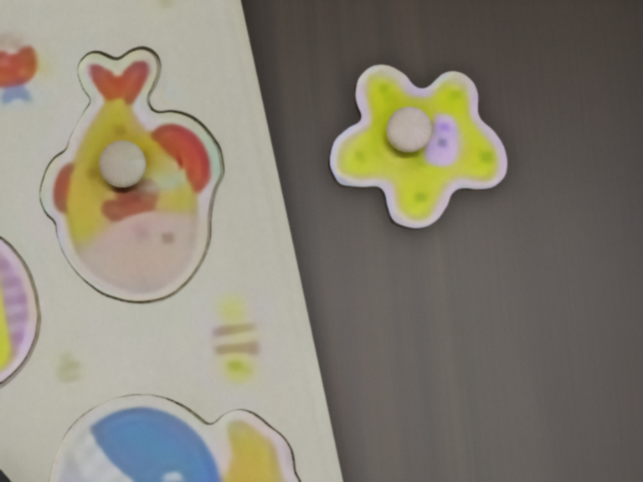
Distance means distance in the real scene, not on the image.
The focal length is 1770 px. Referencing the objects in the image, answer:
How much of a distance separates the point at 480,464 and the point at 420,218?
0.234 ft

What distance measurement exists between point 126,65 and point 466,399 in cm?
13.5

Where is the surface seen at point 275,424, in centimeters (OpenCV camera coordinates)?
(-1.3, 5.0, 48.7)

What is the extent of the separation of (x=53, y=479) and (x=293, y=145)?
0.12 m

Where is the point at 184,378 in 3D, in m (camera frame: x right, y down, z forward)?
(-0.038, 0.038, 0.486)

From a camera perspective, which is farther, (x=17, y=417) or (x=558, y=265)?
(x=558, y=265)

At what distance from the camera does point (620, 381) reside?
508mm

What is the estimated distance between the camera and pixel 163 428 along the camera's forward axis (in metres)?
0.48

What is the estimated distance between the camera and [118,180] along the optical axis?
0.48 metres

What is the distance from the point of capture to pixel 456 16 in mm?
518

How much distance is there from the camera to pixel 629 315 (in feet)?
1.68

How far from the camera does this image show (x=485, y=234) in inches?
20.05

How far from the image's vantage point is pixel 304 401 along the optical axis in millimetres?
489

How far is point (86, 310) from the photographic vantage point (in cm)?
48.6

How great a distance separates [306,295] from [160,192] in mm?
50

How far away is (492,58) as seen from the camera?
51.8 centimetres

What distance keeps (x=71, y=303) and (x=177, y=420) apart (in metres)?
0.04

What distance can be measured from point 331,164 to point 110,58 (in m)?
0.07

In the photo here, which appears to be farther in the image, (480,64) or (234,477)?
(480,64)

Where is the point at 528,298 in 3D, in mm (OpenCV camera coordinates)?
(59, 16, 508)
